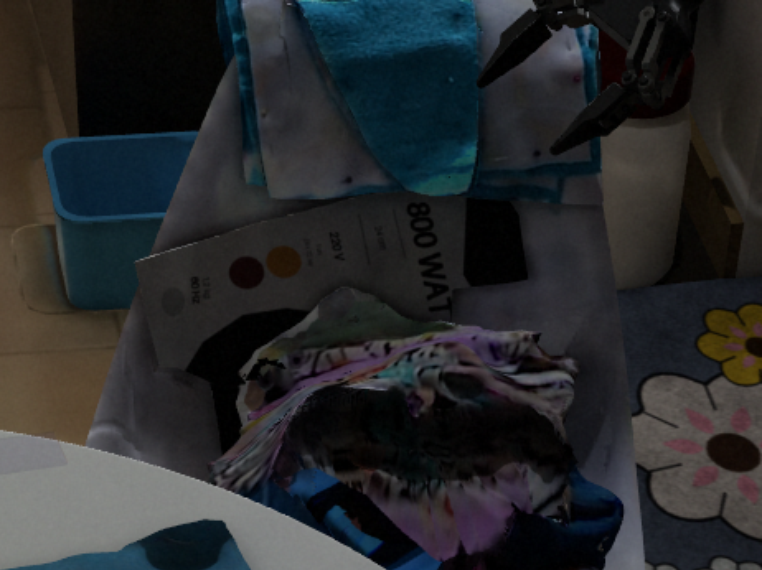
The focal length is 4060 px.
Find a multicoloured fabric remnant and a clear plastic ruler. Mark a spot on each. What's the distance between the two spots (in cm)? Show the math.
Multicoloured fabric remnant: pixel (441, 453), depth ≈ 298.8 cm
Clear plastic ruler: pixel (17, 453), depth ≈ 265.7 cm
Difference across the image ≈ 30.3 cm
Depth difference = 298.8 - 265.7 = 33.1 cm
Total distance = √(difference across the image² + depth difference²) = √(30.3² + 33.1²) = 44.9 cm
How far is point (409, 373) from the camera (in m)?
2.968
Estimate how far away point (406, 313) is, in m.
3.144
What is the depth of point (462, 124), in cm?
305.0
